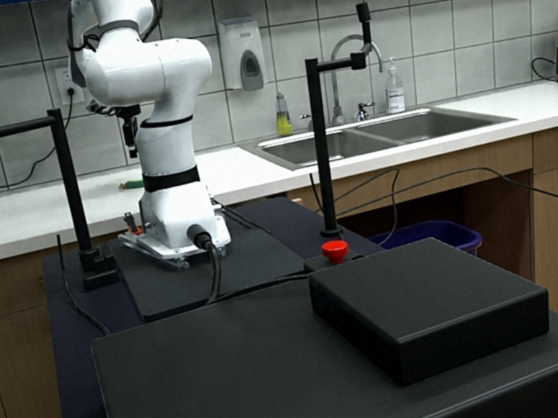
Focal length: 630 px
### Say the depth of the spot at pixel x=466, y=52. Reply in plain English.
The spot at pixel x=466, y=52 appears at a camera distance of 8.7 ft.

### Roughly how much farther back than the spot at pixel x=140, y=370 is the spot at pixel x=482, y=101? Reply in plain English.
How much farther the spot at pixel x=482, y=101 is than the spot at pixel x=140, y=370 from the camera: 6.0 ft.

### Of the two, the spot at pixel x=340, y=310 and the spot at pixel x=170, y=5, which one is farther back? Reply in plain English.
Between the spot at pixel x=340, y=310 and the spot at pixel x=170, y=5, the more distant from the lens is the spot at pixel x=170, y=5.

